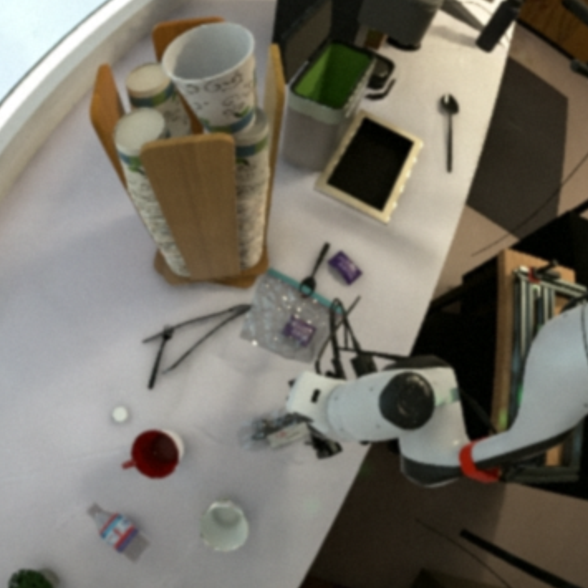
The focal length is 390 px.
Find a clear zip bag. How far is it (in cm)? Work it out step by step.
Pixel: (290, 328)
Edge pixels: (274, 352), (299, 296)
Size in the image = sqrt((299 - 274)^2 + (352 - 296)^2) = 61 px
Physical size ≈ 12.3 cm
Depth = focal length * physical size / size in the image = 390 * 12.3 / 61 = 78.6 cm
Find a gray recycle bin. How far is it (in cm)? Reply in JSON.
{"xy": [322, 123], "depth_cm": 69.2}
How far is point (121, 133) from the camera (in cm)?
35.6
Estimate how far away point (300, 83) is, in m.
0.67
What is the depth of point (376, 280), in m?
0.84
